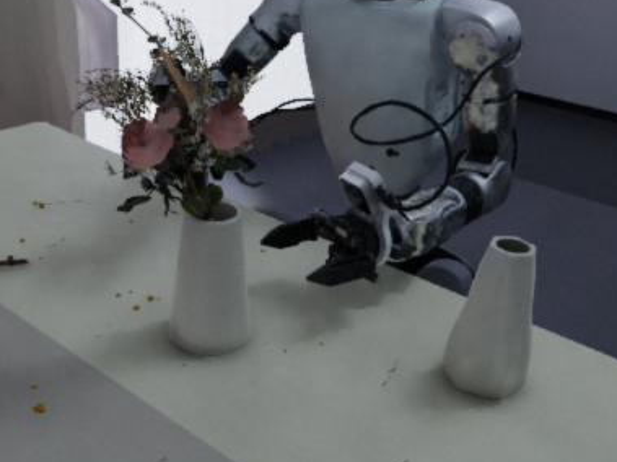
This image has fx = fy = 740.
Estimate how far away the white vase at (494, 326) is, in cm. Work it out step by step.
Actual span: about 15.2 cm
Opposite edges: (477, 395), (517, 237)
Apparent span = sqrt((517 - 477)^2 + (395 - 237)^2) = 163 px
Depth = focal length * actual span / apparent span = 740 * 15.2 / 163 = 69.0 cm
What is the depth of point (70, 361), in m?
0.709
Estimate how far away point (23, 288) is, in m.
0.822
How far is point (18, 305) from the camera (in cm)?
79.2
